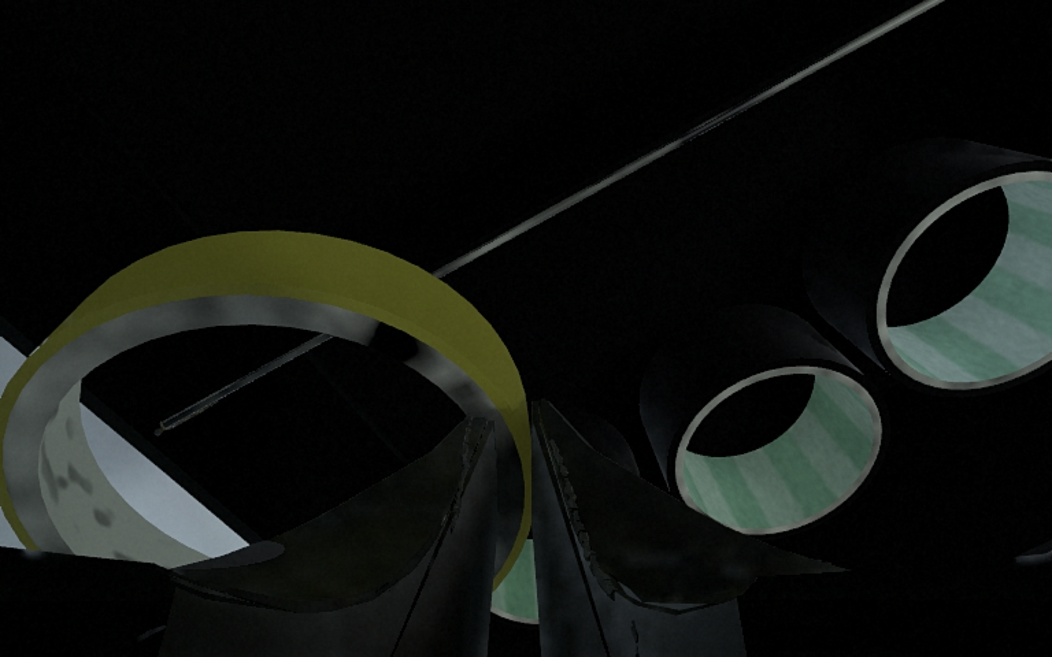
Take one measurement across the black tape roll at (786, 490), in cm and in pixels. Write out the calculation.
Physical span: about 9.8 cm
Edge pixels: (667, 340), (845, 507)
Span in pixels = sqrt((845 - 667)^2 + (507 - 340)^2) = 244 px
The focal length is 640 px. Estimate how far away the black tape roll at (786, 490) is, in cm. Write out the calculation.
Distance from the camera = focal length * physical span / span in pixels = 640 * 9.8 / 244 = 25.7 cm
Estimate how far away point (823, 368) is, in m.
0.231
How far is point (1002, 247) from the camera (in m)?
0.267
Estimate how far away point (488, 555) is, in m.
0.094
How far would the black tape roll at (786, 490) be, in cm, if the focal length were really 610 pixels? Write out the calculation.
Distance from the camera = focal length * physical span / span in pixels = 610 * 9.8 / 244 = 24.5 cm
